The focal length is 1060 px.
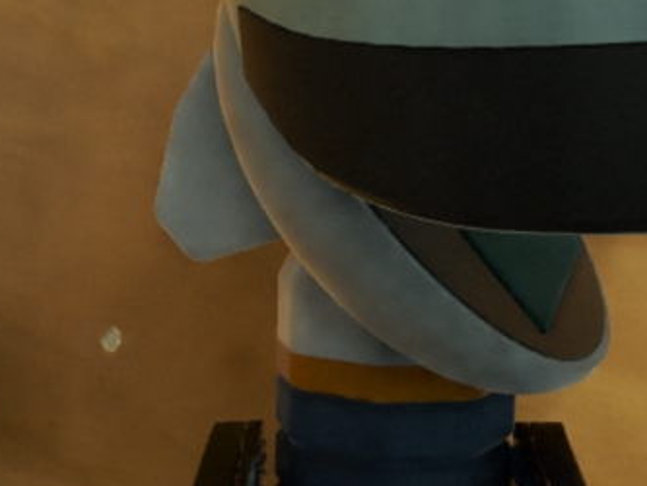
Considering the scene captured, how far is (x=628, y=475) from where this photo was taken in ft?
0.769

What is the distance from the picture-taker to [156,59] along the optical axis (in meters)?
0.204

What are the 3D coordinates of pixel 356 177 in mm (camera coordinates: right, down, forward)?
(3, -6, 97)

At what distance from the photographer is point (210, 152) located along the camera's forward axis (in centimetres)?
13.7

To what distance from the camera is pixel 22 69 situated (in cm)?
19.8

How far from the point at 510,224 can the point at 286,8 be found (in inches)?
1.23

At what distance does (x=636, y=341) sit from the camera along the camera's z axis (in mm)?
233

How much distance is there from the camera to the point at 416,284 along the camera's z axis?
10.8 cm

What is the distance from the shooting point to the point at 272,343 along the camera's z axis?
0.213 metres

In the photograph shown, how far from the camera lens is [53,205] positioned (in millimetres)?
201

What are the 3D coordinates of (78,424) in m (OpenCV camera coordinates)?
(-0.047, 0.035, 0.205)

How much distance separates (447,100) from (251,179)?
35 mm

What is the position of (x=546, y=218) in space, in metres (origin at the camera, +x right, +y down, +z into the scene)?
(0.018, -0.002, 0.086)

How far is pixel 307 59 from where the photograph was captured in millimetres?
99

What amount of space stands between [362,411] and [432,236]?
0.030m
